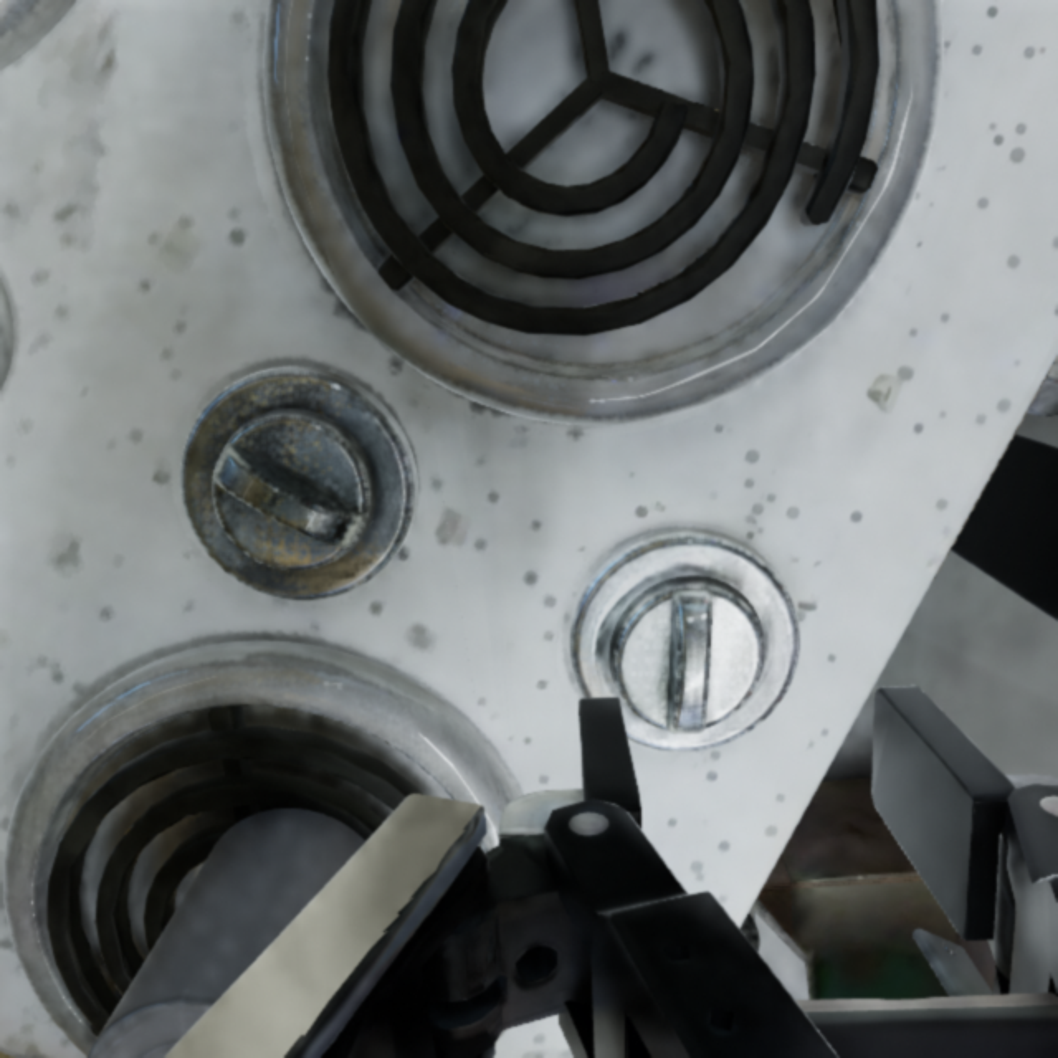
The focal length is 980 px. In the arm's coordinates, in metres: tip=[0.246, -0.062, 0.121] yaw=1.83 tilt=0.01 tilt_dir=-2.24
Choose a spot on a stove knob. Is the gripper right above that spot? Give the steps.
Stove knob: pixel (685, 662)
Spot straight below the gripper: (704, 636)
Error right in the image ~ -0.003 m
Error up in the image ~ -0.005 m
Image right, in the arm's axes = (cos(yaw), sin(yaw)) = (cos(1.83), sin(1.83)) = (-0.256, 0.967)
Image up, in the arm's axes = (-sin(yaw), cos(yaw)) = (-0.967, -0.256)
Move = error right * image right + error up * image up = -0.003 * (-0.256, 0.967) + (-0.005) * (-0.967, -0.256) = (0.006, -0.002) m
Goal = tip + move = (0.246, -0.062) + (0.006, -0.002) = (0.252, -0.064) m
Distance to move = sqrt(0.006**2 + (-0.002)**2) = 0.006 m
Lined up (within 0.02 m)? 0.006 < 0.02, so yes
